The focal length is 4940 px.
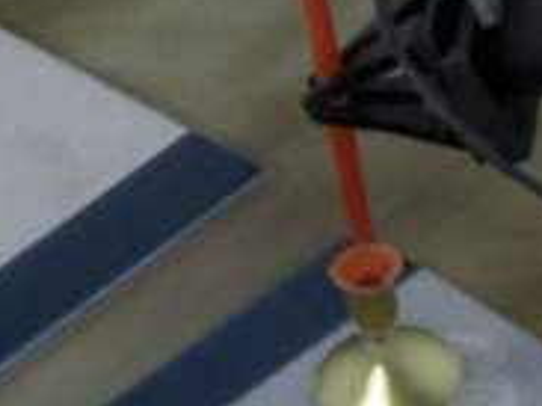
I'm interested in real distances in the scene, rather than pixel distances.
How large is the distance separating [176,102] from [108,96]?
35mm

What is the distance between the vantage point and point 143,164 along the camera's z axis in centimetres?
249.1

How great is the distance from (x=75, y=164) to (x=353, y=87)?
32.7cm

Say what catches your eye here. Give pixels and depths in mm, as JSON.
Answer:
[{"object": "red candle", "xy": [321, 40], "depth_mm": 2199}, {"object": "brass candle holder", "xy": [407, 392], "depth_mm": 2308}]

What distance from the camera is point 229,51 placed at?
2.561m

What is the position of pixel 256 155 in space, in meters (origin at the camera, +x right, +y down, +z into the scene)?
(-0.007, -0.024, 2.491)

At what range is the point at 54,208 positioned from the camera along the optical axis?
8.119ft

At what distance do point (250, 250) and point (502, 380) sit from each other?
0.175 meters

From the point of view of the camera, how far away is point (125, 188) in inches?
97.57

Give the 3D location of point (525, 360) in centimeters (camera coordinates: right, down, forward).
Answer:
(12.0, 7.4, 232.9)

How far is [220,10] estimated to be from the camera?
2590mm

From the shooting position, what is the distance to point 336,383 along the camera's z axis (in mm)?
2321

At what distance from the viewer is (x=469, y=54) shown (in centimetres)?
213.8

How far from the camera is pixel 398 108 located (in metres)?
2.215
